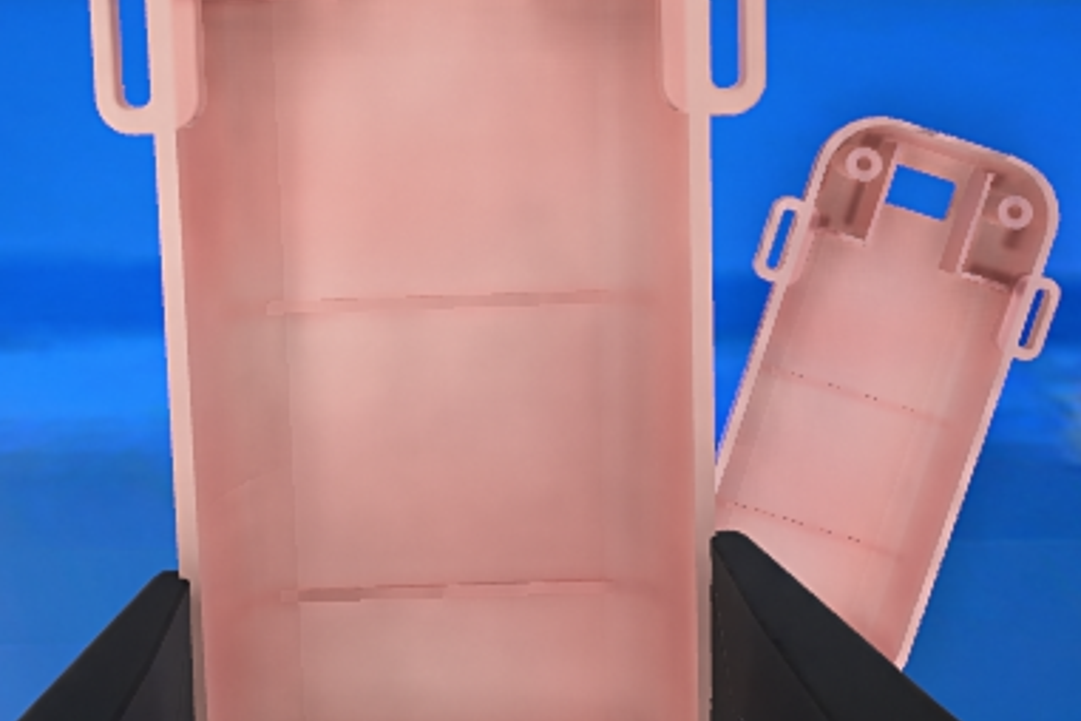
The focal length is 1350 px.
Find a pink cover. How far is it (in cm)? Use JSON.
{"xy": [512, 526], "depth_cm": 11.5}
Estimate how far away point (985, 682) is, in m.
0.244
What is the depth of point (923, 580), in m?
0.231
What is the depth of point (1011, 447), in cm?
24.0
